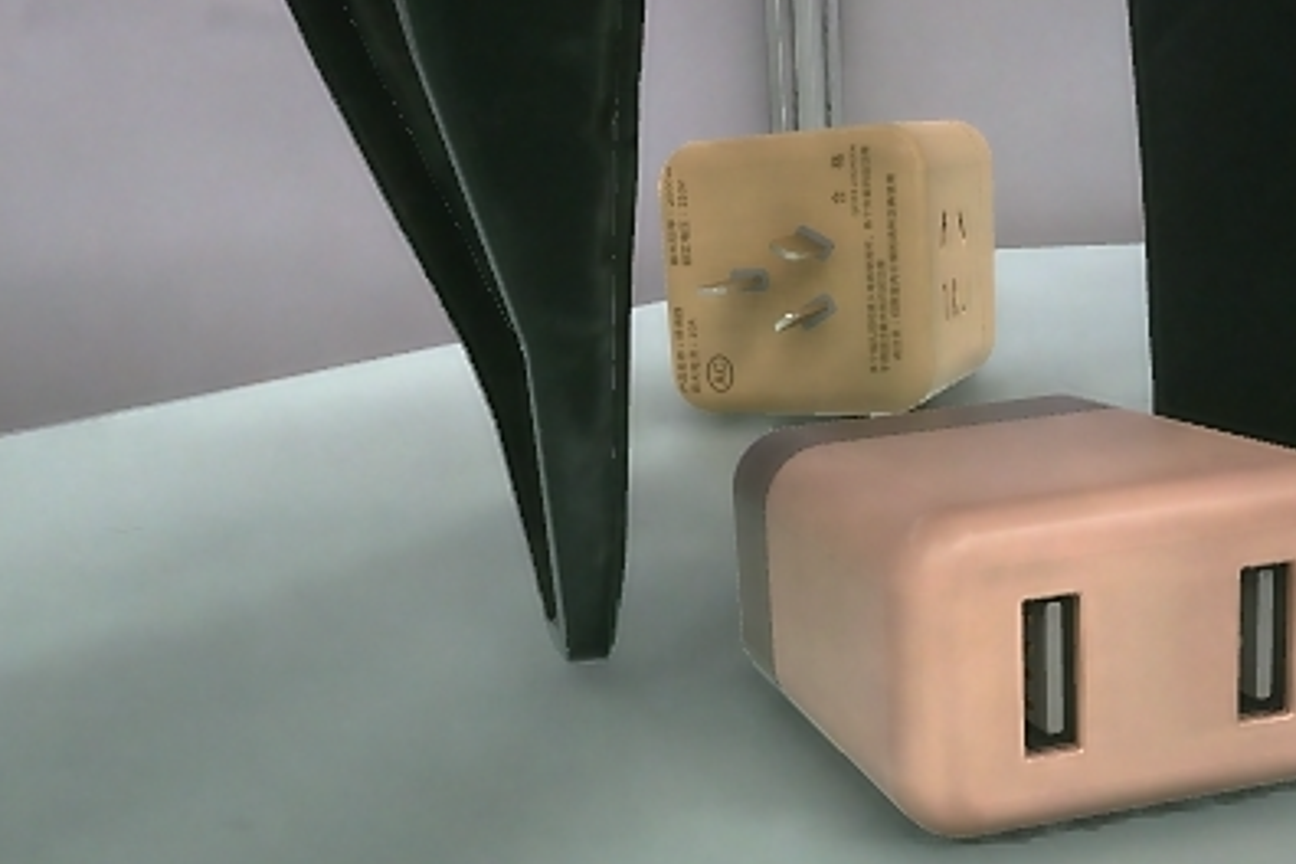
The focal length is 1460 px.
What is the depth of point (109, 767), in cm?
14.6
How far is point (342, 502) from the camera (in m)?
0.262
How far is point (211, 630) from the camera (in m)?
0.190
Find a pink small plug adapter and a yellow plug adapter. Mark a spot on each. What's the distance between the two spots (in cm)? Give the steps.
Pink small plug adapter: at (993, 692), depth ≈ 10.9 cm
Yellow plug adapter: at (764, 234), depth ≈ 29.6 cm
Offset in the image plane ≈ 7.0 cm
Depth offset = 29.6 - 10.9 = 18.7 cm
Straight-line distance = √(offset in the image plane² + depth offset²) = √(7.0² + 18.7²) = 20.0 cm
